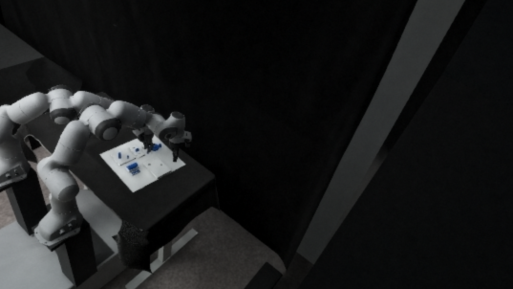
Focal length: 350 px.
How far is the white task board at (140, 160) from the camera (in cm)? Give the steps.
True size ≈ 38.3 cm
Opposite edges: (115, 174), (167, 146)
Apparent size = √((167 - 115)² + (174 - 146)²) = 59 px
Distance = focal length · true size / apparent size = 350 · 38.3 / 59 = 227.2 cm
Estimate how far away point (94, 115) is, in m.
1.545
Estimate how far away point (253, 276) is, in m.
2.632
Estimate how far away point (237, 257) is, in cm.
272.1
